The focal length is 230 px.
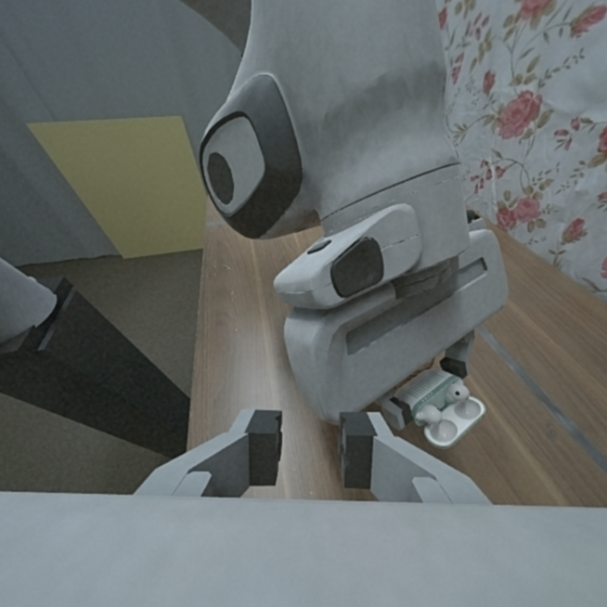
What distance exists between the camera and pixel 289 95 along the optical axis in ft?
0.45

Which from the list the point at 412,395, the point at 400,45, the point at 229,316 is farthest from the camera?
the point at 229,316

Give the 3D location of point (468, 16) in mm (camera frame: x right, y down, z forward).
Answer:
(401, -687, 627)

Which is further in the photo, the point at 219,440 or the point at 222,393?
the point at 222,393

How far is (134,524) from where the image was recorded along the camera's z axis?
31 mm

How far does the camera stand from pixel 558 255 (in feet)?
1.62

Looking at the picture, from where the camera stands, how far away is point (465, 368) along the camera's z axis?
19.9 centimetres

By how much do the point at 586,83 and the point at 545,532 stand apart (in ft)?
2.45

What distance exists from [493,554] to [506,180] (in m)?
0.79

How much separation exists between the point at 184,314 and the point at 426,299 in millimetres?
1667

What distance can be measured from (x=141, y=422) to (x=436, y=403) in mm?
756

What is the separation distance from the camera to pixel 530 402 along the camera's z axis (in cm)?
30.1

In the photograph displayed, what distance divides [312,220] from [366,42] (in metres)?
0.12

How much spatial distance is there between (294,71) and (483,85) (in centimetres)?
76.7

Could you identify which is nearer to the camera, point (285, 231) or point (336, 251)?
point (336, 251)

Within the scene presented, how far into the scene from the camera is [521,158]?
0.55 meters

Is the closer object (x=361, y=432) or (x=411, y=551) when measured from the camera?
(x=411, y=551)

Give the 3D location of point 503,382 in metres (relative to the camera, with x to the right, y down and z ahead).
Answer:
(0.286, 0.118, 0.320)

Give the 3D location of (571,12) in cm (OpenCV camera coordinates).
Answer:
(47.1, -50.3, 45.1)

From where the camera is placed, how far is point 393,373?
0.15 meters

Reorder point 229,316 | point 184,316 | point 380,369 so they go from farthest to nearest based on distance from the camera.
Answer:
point 184,316, point 229,316, point 380,369

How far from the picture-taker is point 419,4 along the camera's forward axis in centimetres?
11.2

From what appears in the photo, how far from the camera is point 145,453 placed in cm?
99.8
